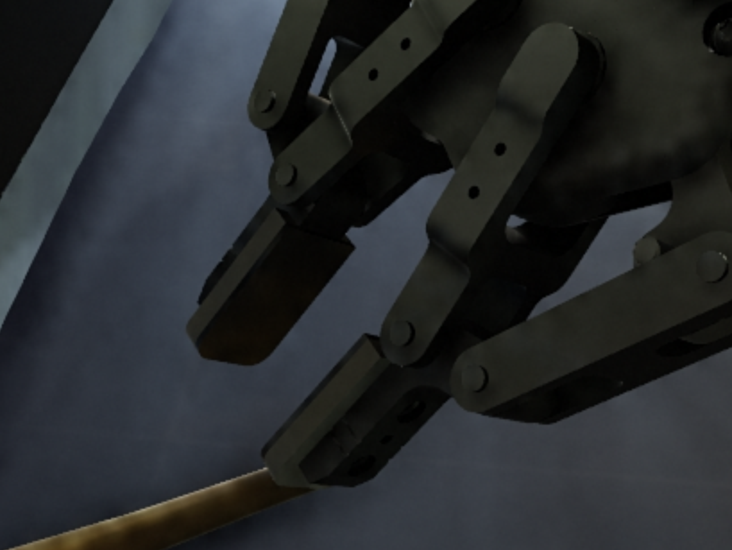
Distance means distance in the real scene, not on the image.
Input: Compute the norm of the vector from the spot at (462, 210) to the spot at (709, 13). A rough figure will do.
Output: approx. 0.05m
Input: Compute the norm of the vector from the spot at (34, 348) to the spot at (528, 120). A rough figure will do.
Output: approx. 0.18m
Input: Compute the norm of the vector from the spot at (52, 167) to the spot at (174, 185). A rough figure will do.
Output: approx. 0.08m
Input: hey which is further back, the spot at (34, 348) or the spot at (226, 276)
Output: the spot at (34, 348)
